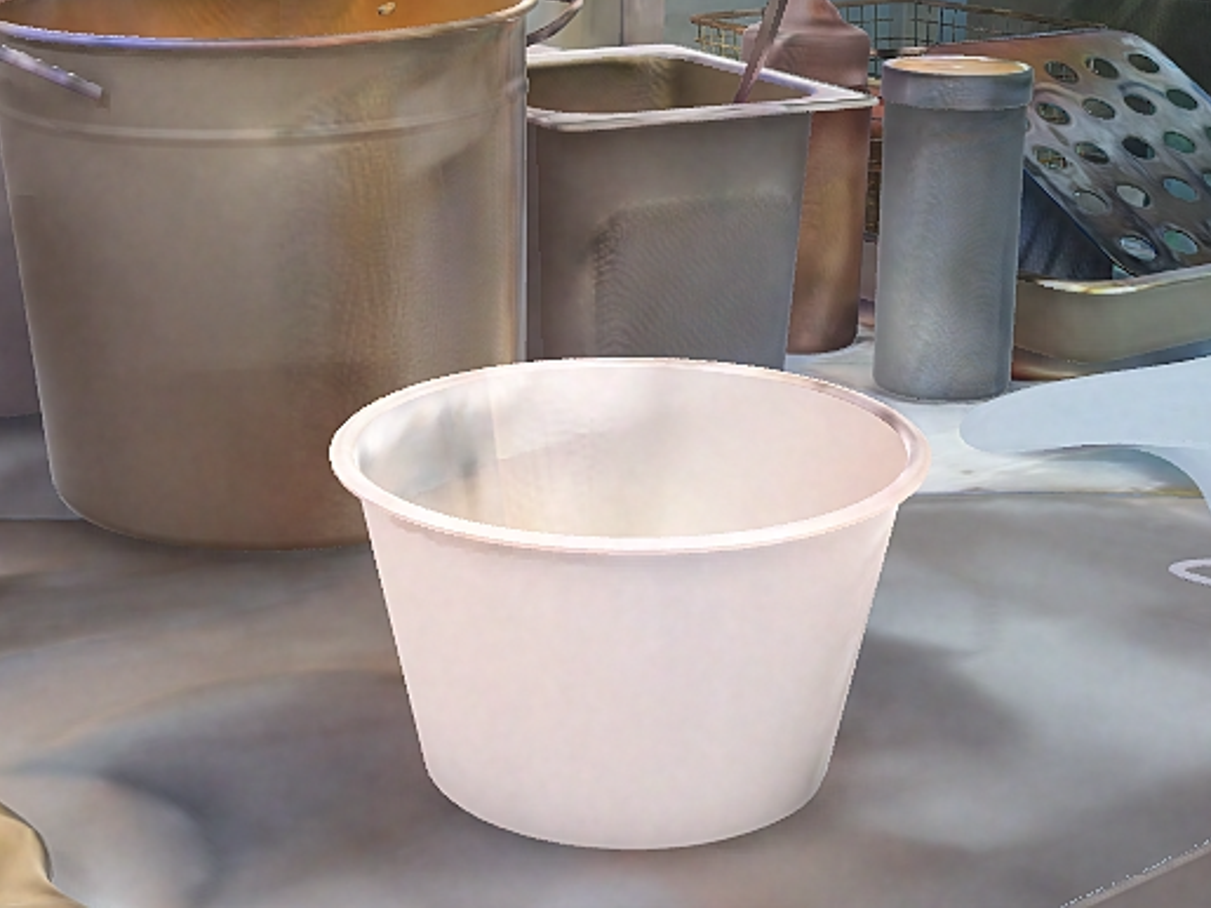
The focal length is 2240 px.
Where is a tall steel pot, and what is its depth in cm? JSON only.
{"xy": [255, 231], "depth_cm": 78.2}
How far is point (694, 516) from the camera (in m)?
0.712
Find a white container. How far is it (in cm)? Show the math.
Location: (605, 558)
Edge pixels: (385, 603), (872, 603)
Size in pixels = 872 − 385 = 487 px
Physical size ≈ 13.3 cm
Depth = focal length × physical size ÷ size in pixels = 2240 × 13.3 ÷ 487 = 61.2 cm
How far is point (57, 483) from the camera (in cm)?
87.0
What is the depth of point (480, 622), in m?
0.588
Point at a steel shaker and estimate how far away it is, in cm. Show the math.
Location: (967, 283)
Edge pixels: (943, 401), (955, 110)
Size in pixels = √((955 − 943)² + (401 − 110)²) = 291 px
Physical size ≈ 13.0 cm
Depth = focal length × physical size ÷ size in pixels = 2240 × 13.0 ÷ 291 = 100.1 cm
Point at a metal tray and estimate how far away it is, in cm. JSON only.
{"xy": [1068, 316], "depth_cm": 103.6}
